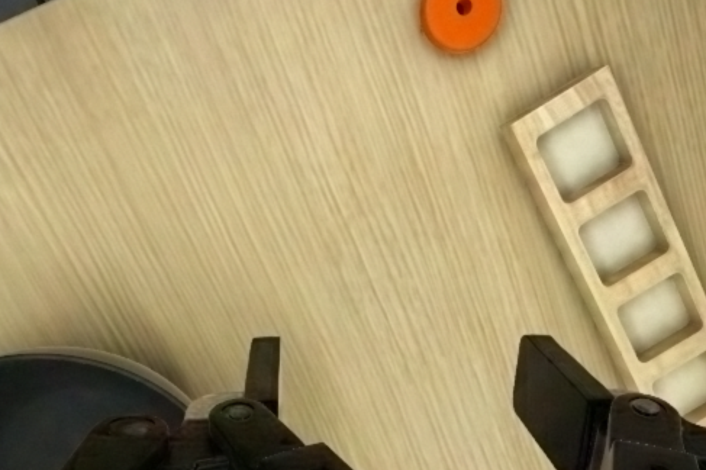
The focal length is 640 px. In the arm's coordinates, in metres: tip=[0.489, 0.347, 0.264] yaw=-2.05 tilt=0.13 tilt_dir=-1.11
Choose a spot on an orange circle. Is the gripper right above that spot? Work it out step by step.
Orange circle: at (450, 22)
Spot straight below the gripper: (312, 255)
Gap right in the image ≈ 0.063 m
Gap up in the image ≈ 0.108 m
Image right, in the arm's axes = (cos(yaw), sin(yaw)) = (cos(-2.05), sin(-2.05)) = (-0.461, -0.887)
Image up, in the arm's axes = (-sin(yaw), cos(yaw)) = (0.887, -0.461)
Move = gap right · image right + gap up · image up = 0.063 · (-0.461, -0.887) + 0.108 · (0.887, -0.461) = (0.067, -0.106) m
Target = tip + move = (0.489, 0.347) + (0.067, -0.106) = (0.556, 0.241) m
Length of the move = √(0.067² + (-0.106)²) = 0.125 m
Lined up (within 0.02 m)? 0.125 ≥ 0.02, so no
